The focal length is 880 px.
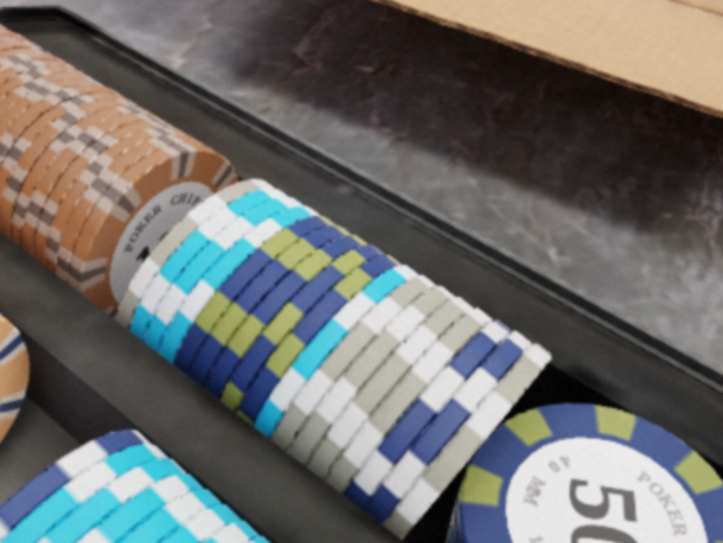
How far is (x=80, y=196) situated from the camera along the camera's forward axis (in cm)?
14.6

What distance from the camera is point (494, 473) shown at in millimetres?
127

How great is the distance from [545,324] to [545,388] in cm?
1.0

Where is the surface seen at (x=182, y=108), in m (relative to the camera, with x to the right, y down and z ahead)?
(-0.038, -0.034, 0.183)

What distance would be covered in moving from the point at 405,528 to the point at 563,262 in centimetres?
12.6

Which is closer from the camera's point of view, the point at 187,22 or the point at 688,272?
the point at 688,272

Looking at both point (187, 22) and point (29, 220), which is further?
point (187, 22)

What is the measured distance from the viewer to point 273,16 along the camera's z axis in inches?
12.15

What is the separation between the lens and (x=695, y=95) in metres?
0.20

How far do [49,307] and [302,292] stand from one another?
45 millimetres

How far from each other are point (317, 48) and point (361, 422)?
0.653ft

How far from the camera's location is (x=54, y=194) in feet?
0.49

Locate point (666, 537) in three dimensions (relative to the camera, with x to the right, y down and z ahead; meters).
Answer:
(0.041, 0.036, 0.123)

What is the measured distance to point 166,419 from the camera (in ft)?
0.43

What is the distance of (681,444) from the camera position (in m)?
0.13

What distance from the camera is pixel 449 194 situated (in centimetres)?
24.8

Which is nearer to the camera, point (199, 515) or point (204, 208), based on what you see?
point (199, 515)

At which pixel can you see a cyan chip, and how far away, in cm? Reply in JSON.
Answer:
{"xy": [122, 528], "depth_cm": 10.4}

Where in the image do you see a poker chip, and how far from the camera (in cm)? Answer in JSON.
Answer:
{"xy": [331, 334], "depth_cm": 12.7}
